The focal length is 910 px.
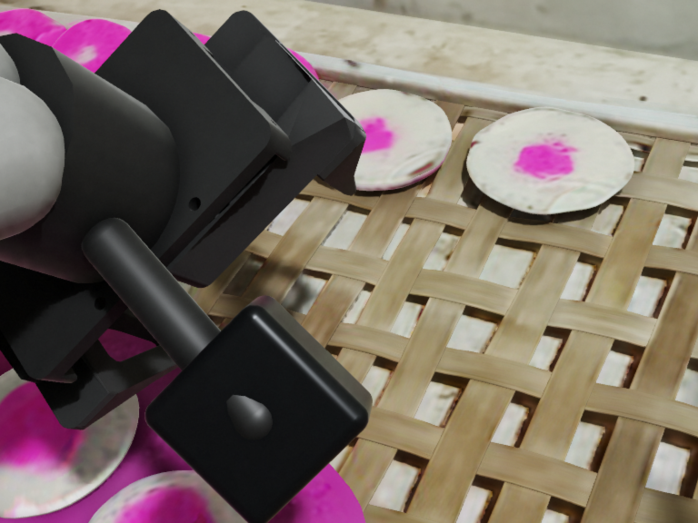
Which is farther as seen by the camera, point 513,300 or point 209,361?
point 513,300

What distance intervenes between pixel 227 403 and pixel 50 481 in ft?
0.61

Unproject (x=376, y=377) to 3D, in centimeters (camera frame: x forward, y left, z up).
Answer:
(42.9, -1.3, -5.4)

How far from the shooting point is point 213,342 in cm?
22.3

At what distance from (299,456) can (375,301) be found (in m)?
0.22

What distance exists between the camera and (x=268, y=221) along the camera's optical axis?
0.908 ft

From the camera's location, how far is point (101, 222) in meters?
0.24

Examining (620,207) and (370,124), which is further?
(370,124)

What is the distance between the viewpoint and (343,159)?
27.7 cm

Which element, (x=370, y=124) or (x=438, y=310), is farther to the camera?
(x=370, y=124)

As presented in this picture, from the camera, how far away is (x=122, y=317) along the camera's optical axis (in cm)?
34.3

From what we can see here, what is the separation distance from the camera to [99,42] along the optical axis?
600mm

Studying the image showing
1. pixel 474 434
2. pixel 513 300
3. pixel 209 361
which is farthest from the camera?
pixel 513 300

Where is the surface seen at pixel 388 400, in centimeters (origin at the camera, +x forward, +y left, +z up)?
(40.2, -1.7, -6.1)

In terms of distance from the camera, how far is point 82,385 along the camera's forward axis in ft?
0.96

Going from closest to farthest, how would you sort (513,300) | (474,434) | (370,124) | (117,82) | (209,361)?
1. (209,361)
2. (117,82)
3. (474,434)
4. (513,300)
5. (370,124)

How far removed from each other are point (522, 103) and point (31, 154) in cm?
35.8

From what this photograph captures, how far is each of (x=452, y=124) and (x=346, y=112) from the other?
0.849ft

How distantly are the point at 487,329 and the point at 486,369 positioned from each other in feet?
0.12

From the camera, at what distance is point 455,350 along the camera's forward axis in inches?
16.42

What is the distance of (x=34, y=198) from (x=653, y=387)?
0.920ft

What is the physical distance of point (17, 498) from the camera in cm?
37.2

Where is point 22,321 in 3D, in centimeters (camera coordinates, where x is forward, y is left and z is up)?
(27.2, 9.7, -1.8)
